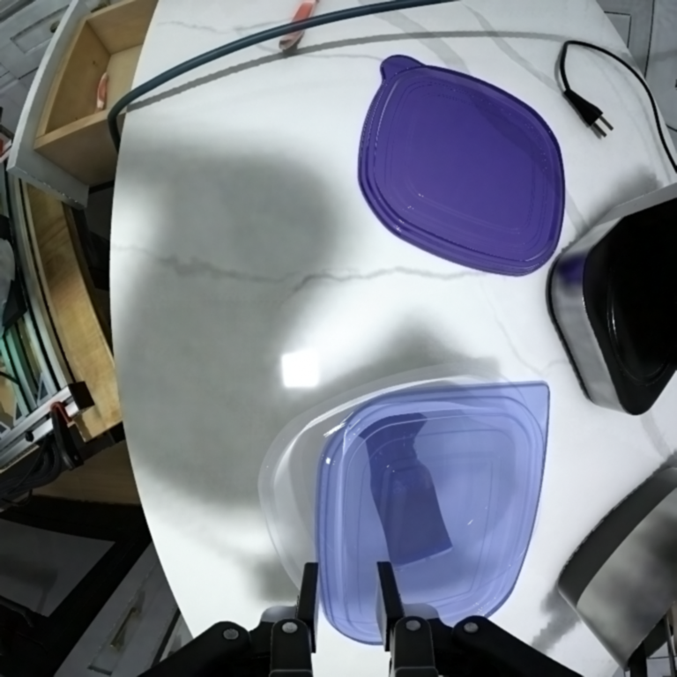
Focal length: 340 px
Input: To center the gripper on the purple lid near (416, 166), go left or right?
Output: right
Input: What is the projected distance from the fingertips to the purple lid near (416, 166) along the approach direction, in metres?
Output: 0.089
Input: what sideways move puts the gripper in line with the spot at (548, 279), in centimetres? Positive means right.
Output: +15.8
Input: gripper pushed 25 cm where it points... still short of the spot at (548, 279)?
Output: no
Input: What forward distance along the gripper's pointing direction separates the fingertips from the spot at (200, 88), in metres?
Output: 0.082
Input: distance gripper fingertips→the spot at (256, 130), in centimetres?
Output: 27.6
